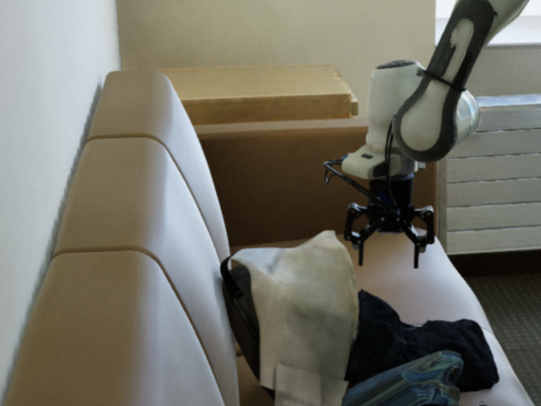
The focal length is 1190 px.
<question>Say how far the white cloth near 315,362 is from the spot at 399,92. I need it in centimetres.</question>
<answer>About 45 cm</answer>
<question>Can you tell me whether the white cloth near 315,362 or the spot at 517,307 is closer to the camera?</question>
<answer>The white cloth near 315,362</answer>
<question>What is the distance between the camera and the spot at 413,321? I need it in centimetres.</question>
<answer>About 231 cm</answer>
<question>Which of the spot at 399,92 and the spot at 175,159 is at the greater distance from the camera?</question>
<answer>The spot at 175,159</answer>
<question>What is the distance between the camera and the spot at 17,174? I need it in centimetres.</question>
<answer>About 139 cm</answer>
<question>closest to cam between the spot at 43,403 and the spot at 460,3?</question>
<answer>The spot at 43,403</answer>
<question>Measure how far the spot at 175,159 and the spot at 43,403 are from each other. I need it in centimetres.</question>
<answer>About 105 cm</answer>
